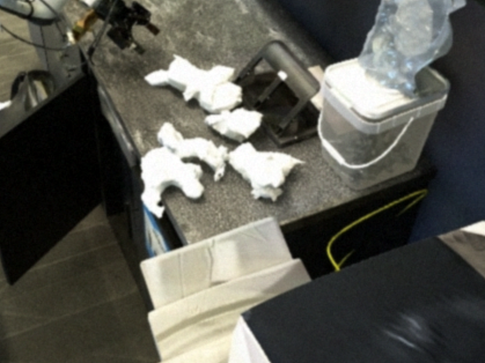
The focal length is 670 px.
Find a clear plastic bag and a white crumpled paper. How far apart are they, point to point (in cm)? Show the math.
Clear plastic bag: pixel (389, 49), depth: about 140.6 cm
White crumpled paper: pixel (178, 75), depth: about 172.7 cm
Difference in the image plane: about 46.7 cm
Depth difference = 172.7 - 140.6 = 32.1 cm
Total distance = sqrt(difference in the image plane^2 + depth difference^2) = sqrt(46.7^2 + 32.1^2) = 56.7 cm
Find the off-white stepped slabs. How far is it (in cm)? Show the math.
Position in the image: (242, 249)
Edge pixels: (147, 286), (283, 236)
Size in pixels = sqrt((283 - 147)^2 + (286 - 236)^2) = 145 px
True size: about 29.5 cm
Depth = focal length * true size / size in pixels = 670 * 29.5 / 145 = 136.3 cm
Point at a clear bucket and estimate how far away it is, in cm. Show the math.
Position in the image: (394, 150)
Edge pixels: (318, 130), (423, 145)
Size in pixels = sqrt((423 - 318)^2 + (145 - 130)^2) = 106 px
True size: about 24.2 cm
Depth = focal length * true size / size in pixels = 670 * 24.2 / 106 = 153.0 cm
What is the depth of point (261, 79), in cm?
181.6
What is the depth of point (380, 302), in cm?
94.2
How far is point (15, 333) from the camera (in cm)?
219.9
